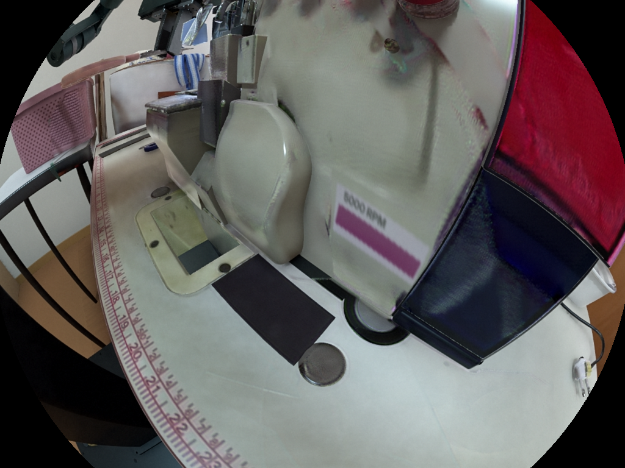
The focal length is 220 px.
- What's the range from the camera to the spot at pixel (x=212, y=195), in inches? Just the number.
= 6.1
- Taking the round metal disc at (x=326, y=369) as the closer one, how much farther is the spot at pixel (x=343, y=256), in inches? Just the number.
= 1.3
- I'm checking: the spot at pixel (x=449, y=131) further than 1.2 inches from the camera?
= yes
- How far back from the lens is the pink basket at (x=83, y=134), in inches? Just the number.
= 12.3
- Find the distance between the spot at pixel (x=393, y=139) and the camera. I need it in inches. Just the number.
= 3.2
